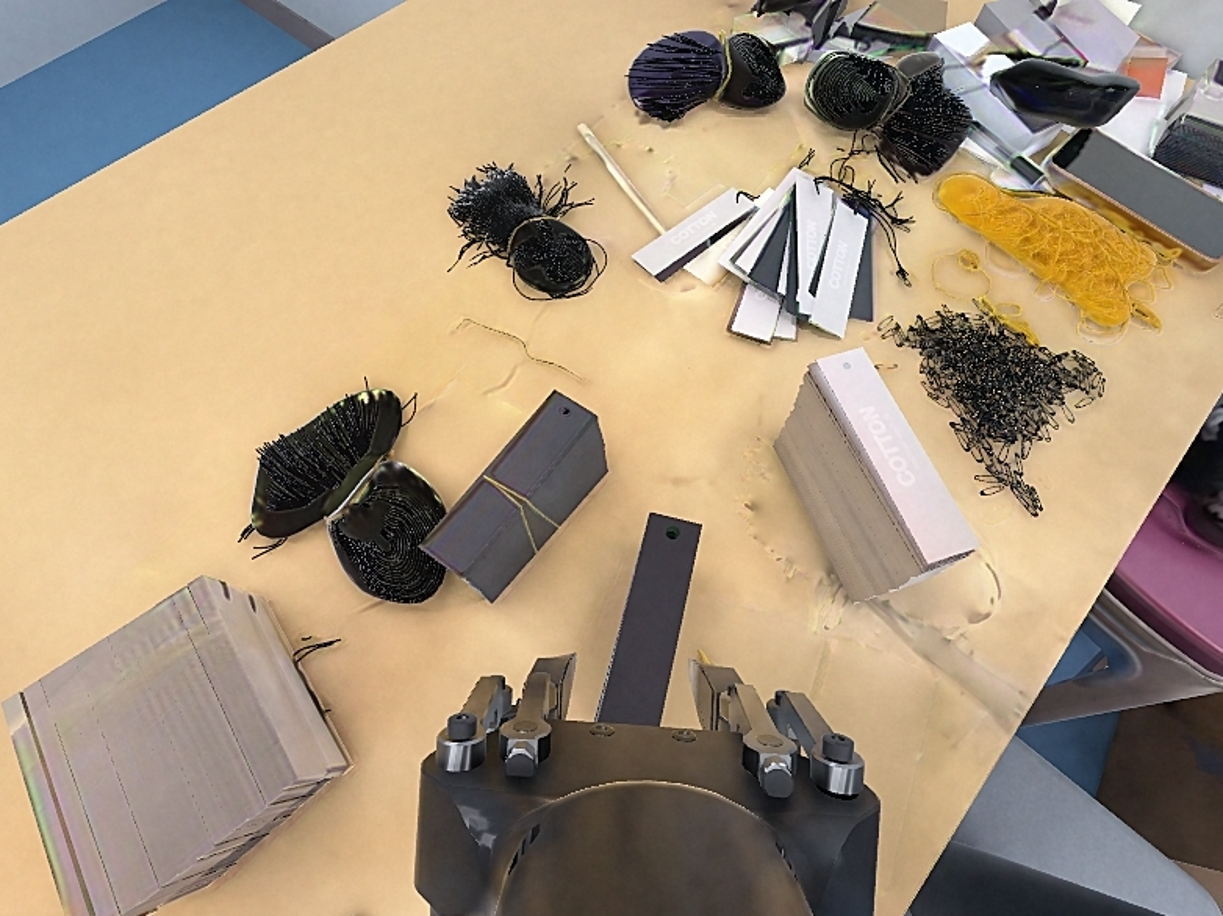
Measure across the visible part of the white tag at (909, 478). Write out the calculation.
Physical span ≈ 12.5 cm
Edges: (835, 355), (954, 554)
Span in pixels = sqrt((954 - 835)^2 + (554 - 355)^2) = 232 px
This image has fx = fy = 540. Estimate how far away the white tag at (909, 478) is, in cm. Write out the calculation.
Depth = focal length * physical span / span in pixels = 540 * 12.5 / 232 = 29.1 cm
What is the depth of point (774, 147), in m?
0.54
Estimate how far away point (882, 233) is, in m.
0.49
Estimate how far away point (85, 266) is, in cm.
48.4
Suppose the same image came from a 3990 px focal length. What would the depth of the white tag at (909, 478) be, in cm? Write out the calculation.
Depth = focal length * physical span / span in pixels = 3990 * 12.5 / 232 = 215.0 cm
